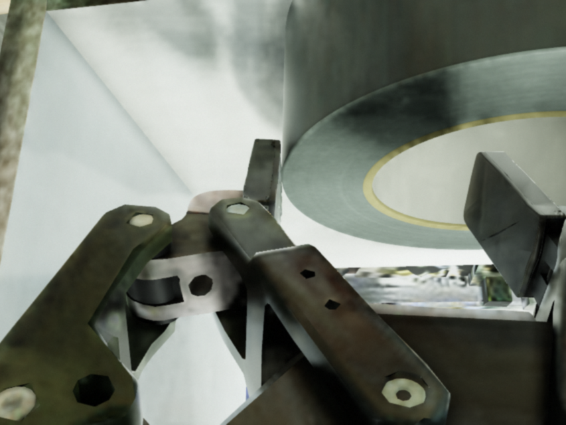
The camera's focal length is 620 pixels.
How much distance separates the camera from the point at (105, 252)?
(1) 10.8 cm
(2) 6.6 cm
Answer: 1
How much distance separates the camera from the point at (30, 298)?
(1) 25.2 cm
(2) 37.6 cm
(3) 16.8 cm
Answer: 3
How much distance separates the camera from the point at (509, 184)?
(1) 28.0 cm
(2) 53.1 cm
(3) 14.8 cm
(4) 100.6 cm
Answer: 3
How much distance separates the camera from the point at (73, 342)?
(1) 16.8 cm
(2) 8.8 cm
Answer: 2
How much distance separates the camera from the point at (161, 125)?
(1) 24.8 cm
(2) 16.9 cm
Answer: 1
